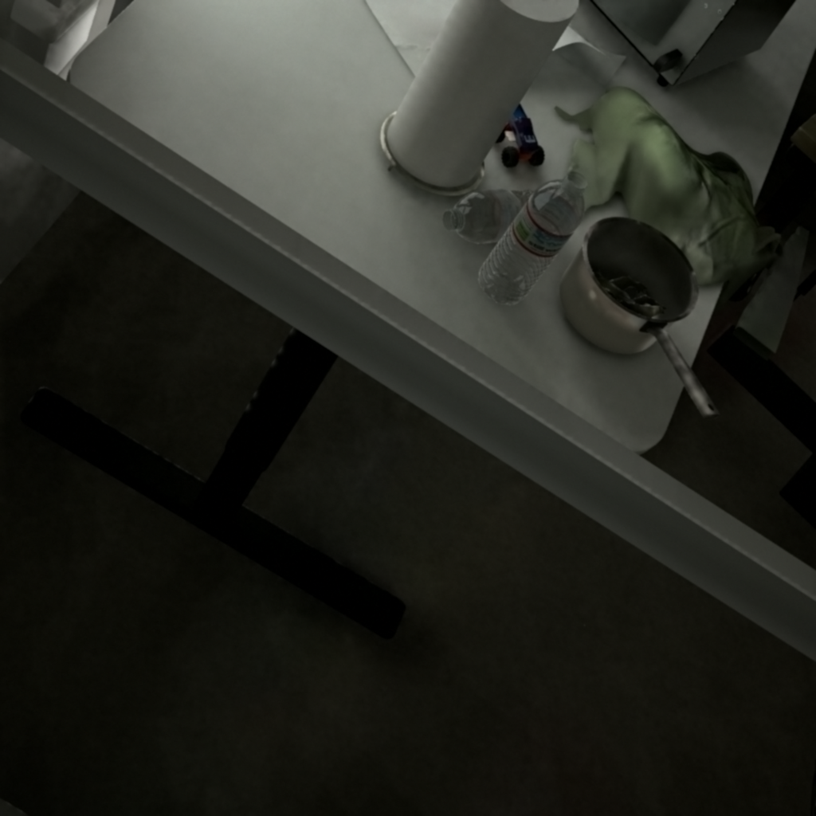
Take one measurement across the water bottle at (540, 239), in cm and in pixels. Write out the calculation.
True span ≈ 6.2 cm
Edges: (513, 220), (558, 252)
Span in pixels = √((558 - 513)² + (252 - 220)²) = 55 px
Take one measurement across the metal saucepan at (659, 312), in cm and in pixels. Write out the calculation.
True span ≈ 12.7 cm
Edges: (633, 352), (691, 265)
Span in pixels = √((691 - 633)² + (352 - 265)²) = 105 px
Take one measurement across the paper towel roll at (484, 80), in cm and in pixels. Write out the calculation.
True span ≈ 11.8 cm
Edges: (431, 47), (519, 102)
Span in pixels = √((519 - 431)² + (102 - 47)²) = 104 px
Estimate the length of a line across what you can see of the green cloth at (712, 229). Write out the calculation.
True span ≈ 37.8 cm
Edges: (575, 114), (794, 297)
Span in pixels = √((794 - 575)² + (297 - 114)²) = 285 px
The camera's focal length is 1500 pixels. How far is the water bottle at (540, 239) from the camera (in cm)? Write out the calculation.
Distance from the camera = focal length · true span / span in pixels = 1500 · 6.2 / 55 = 169.1 cm
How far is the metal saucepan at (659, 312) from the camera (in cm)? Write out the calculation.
Distance from the camera = focal length · true span / span in pixels = 1500 · 12.7 / 105 = 181.4 cm
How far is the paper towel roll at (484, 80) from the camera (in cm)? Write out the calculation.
Distance from the camera = focal length · true span / span in pixels = 1500 · 11.8 / 104 = 170.2 cm
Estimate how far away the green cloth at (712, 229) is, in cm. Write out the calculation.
Distance from the camera = focal length · true span / span in pixels = 1500 · 37.8 / 285 = 198.9 cm
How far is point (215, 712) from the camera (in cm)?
214.6
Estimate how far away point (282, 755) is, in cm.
215.1
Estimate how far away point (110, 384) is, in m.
2.380
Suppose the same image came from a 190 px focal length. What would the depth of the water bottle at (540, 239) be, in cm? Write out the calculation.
Distance from the camera = focal length · true span / span in pixels = 190 · 6.2 / 55 = 21.4 cm
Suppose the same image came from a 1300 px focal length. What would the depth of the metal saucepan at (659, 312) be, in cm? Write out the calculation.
Distance from the camera = focal length · true span / span in pixels = 1300 · 12.7 / 105 = 157.2 cm
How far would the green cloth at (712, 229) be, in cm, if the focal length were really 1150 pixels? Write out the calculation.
Distance from the camera = focal length · true span / span in pixels = 1150 · 37.8 / 285 = 152.5 cm
